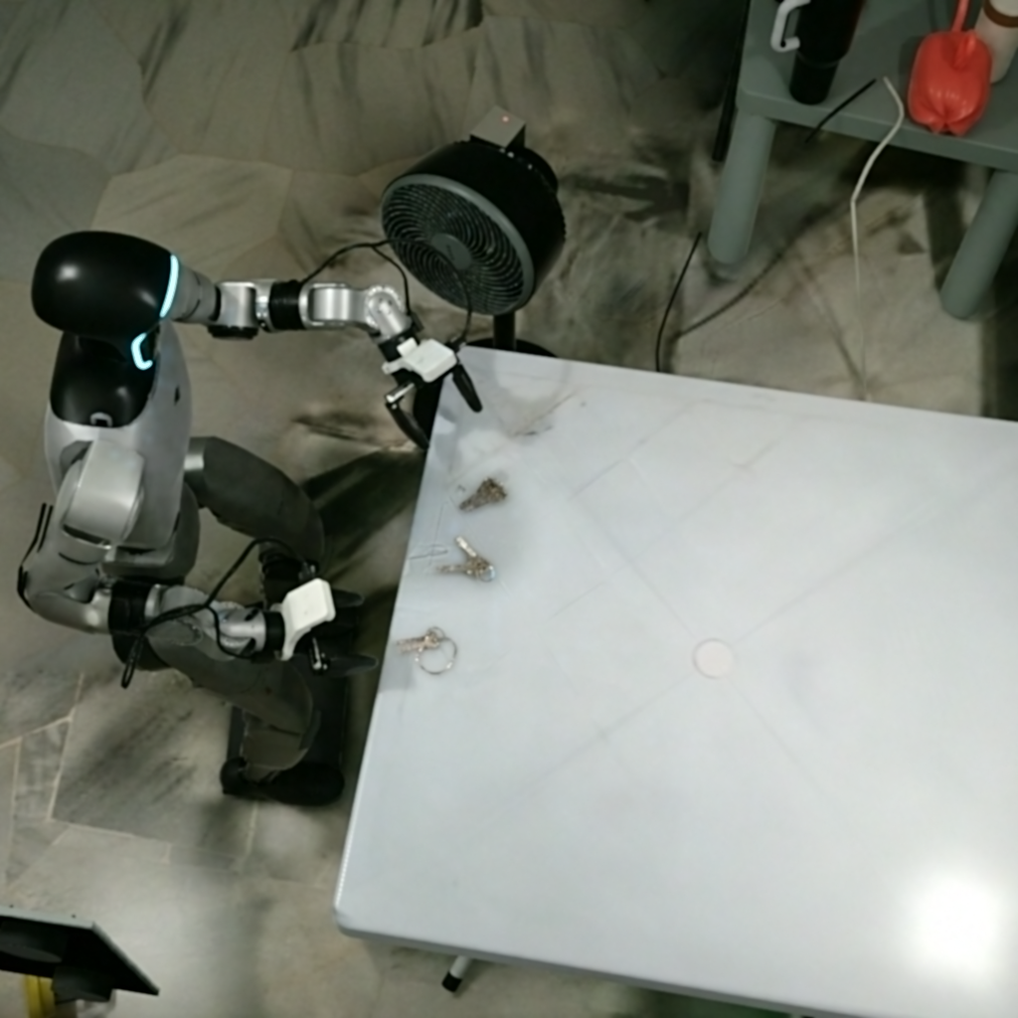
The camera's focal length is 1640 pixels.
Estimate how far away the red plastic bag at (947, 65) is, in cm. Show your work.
Real size ≈ 12.3 cm
Edge pixels: (915, 60), (991, 72)
Size in pixels = √((991 - 915)² + (72 - 60)²) = 77 px
Depth = focal length × real size / size in pixels = 1640 × 12.3 / 77 = 262.0 cm
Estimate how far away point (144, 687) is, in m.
2.756
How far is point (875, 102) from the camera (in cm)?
275.1
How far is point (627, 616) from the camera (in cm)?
201.9
